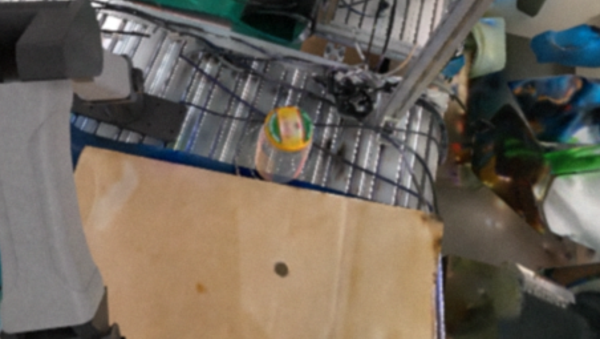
Roughly how far is the clear jar located at [279, 165] from pixel [556, 241] in the actual scene (millimeters)?
=> 1090
Roughly how far is pixel [254, 173] from pixel [582, 153] in the actual scene (millimeters)?
=> 913
Roughly how far is pixel [240, 205] from pixel [527, 24] in the actual scene (millimeters)?
=> 1415
Roughly how far is pixel [579, 153] from pixel [67, 273] in the actual scene (millimeters)?
=> 1238
From this vantage point, how far off is the clear jar located at [279, 165] (millimeters)?
=> 634
